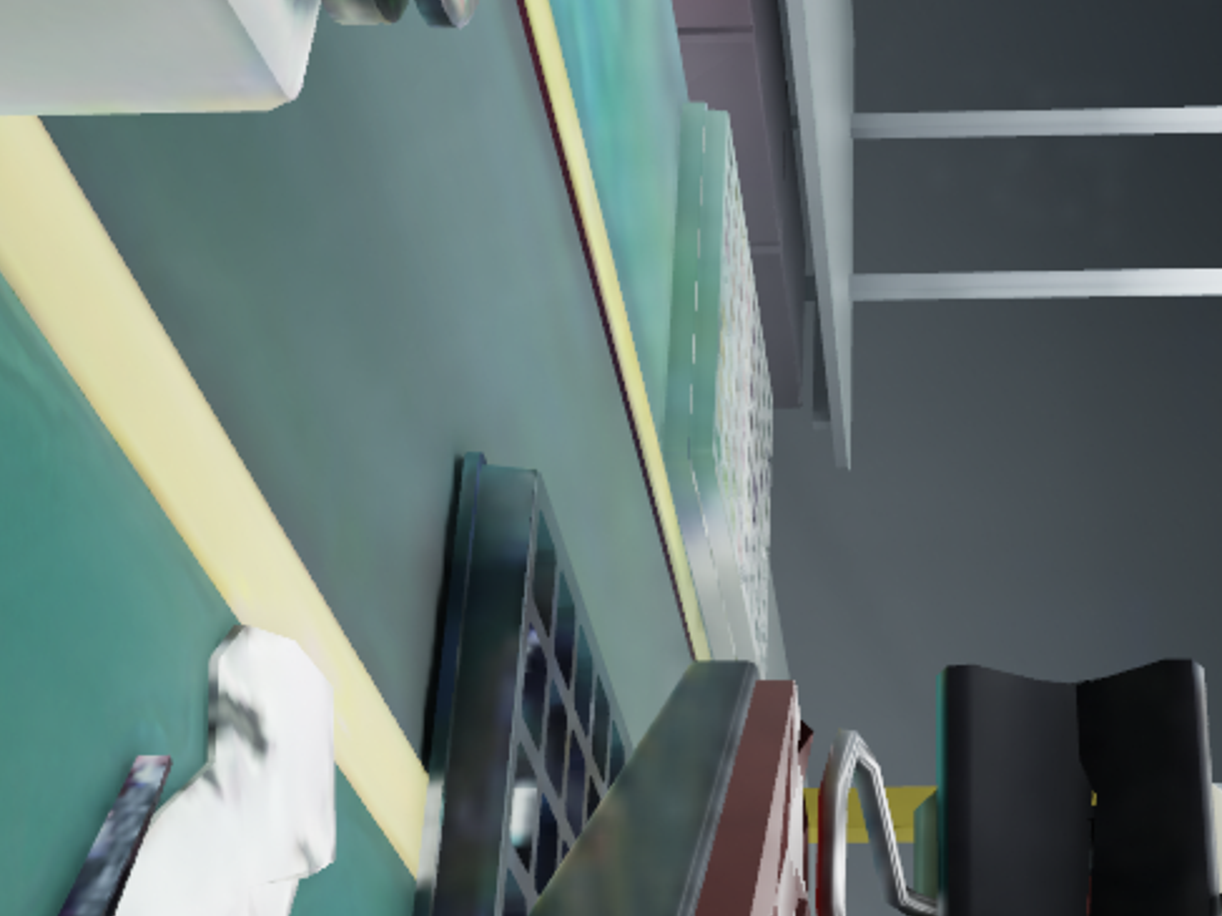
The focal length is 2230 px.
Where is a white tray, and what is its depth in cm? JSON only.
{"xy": [723, 345], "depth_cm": 168.6}
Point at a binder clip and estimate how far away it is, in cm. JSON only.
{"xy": [1030, 877], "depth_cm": 13.2}
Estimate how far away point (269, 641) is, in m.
0.647
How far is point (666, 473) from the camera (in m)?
1.607
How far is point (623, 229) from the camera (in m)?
1.411
